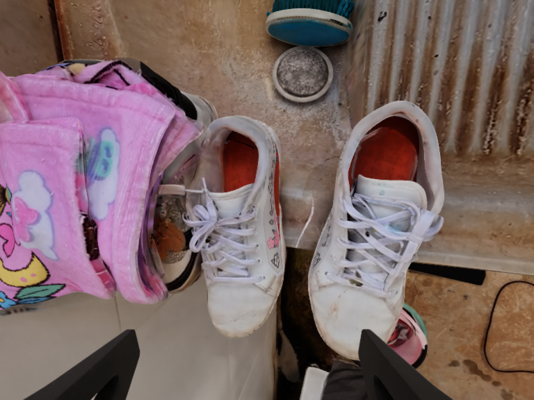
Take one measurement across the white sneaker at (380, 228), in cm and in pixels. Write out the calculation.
Physical size ≈ 20.4 cm
Endpoints: (345, 356), (415, 104)
Size in the image = √((415 − 345)² + (356 − 104)²) = 262 px
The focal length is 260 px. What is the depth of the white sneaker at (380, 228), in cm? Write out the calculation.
Distance = focal length × physical size / size in the image = 260 × 20.4 / 262 = 20.2 cm
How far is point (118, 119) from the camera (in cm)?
18.8
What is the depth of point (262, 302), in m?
0.24
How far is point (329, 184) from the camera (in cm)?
28.1
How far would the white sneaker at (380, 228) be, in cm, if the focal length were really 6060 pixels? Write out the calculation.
Distance = focal length × physical size / size in the image = 6060 × 20.4 / 262 = 471.8 cm
